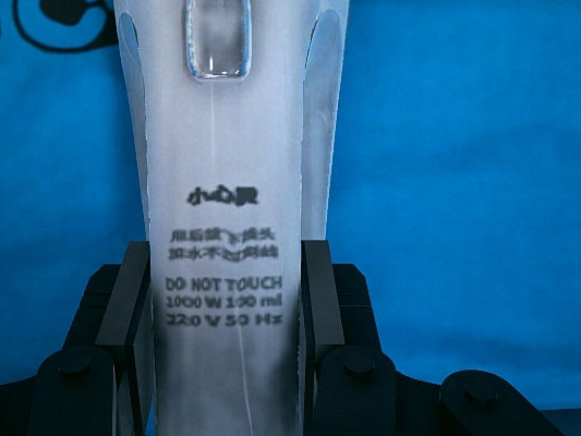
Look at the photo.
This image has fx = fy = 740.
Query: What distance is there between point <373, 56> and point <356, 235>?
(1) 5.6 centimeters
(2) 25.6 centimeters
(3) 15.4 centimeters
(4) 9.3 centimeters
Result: 1
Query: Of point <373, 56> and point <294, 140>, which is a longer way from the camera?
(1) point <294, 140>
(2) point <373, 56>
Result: 2
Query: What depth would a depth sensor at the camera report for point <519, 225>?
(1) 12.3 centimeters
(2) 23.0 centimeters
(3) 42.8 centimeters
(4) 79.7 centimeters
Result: 2
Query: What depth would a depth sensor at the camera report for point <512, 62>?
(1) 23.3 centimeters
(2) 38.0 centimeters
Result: 1
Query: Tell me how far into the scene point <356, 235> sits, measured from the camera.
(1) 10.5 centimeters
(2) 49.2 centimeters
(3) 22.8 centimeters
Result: 3
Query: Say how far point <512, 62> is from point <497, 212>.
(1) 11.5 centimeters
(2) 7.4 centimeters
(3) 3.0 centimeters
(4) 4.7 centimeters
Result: 4
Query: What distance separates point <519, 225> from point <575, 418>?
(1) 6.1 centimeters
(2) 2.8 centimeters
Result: 1
